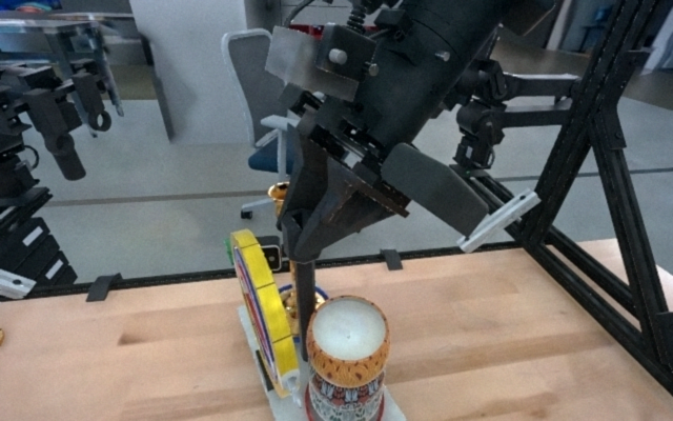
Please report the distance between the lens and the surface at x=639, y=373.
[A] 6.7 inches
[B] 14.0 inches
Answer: [B]
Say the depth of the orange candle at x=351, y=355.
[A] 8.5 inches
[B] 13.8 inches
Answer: [A]
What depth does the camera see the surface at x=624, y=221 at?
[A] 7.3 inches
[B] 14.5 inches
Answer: [B]
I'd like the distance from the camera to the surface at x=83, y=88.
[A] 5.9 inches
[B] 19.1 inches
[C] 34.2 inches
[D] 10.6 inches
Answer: [B]
